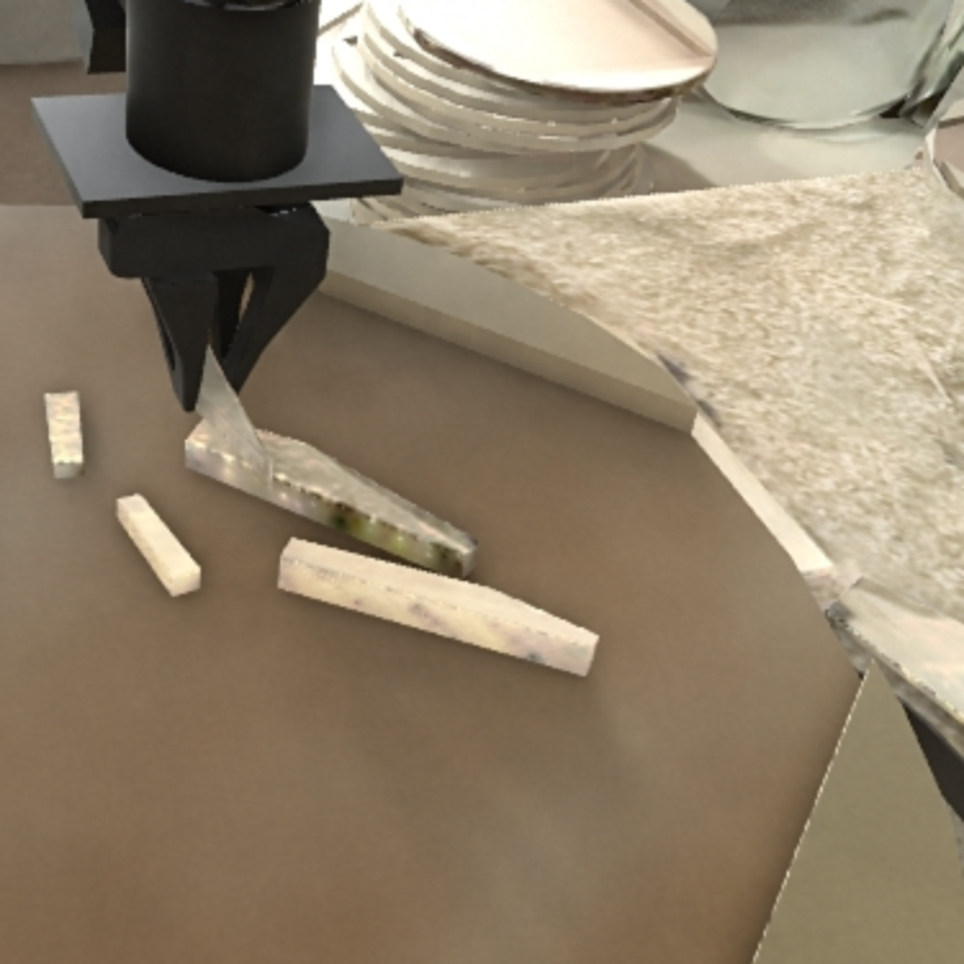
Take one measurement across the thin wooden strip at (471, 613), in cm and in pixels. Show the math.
Actual size ≈ 11.6 cm
Opposite edges: (280, 558), (595, 649)
Size in the image = √((595 - 280)² + (649 - 558)²) = 328 px
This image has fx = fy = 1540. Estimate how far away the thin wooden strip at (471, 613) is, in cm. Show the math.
Distance = focal length × actual size / size in the image = 1540 × 11.6 / 328 = 54.5 cm
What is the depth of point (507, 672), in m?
0.540
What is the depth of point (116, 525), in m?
0.568
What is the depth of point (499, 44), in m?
2.101
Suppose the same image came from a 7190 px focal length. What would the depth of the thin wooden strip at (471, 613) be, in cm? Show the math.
Distance = focal length × actual size / size in the image = 7190 × 11.6 / 328 = 254.3 cm
